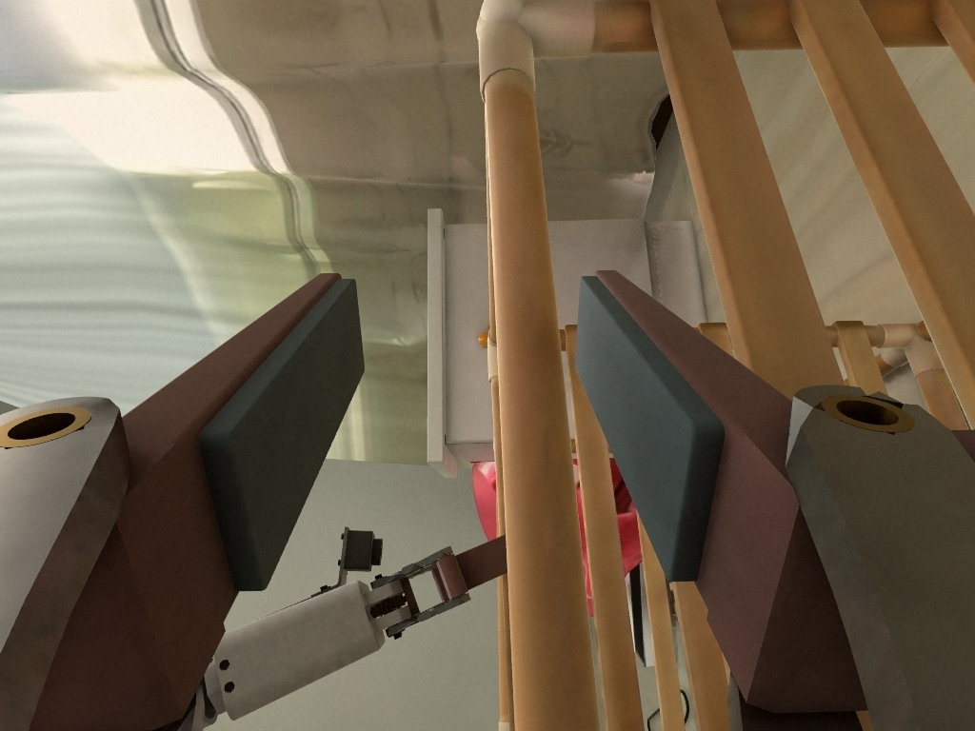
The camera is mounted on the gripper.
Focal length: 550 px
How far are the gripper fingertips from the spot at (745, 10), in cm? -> 17.9
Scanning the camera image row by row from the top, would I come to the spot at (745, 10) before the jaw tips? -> yes
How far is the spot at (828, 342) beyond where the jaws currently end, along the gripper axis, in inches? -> 0.8
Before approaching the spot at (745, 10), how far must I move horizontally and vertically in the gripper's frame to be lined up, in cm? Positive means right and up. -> (+10.1, +7.6)
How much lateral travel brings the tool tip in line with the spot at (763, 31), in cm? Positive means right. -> +10.9
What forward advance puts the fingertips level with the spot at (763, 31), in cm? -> 12.7
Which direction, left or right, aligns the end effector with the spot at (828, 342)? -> right
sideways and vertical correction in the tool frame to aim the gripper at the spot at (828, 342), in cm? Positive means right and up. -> (+8.8, -1.2)
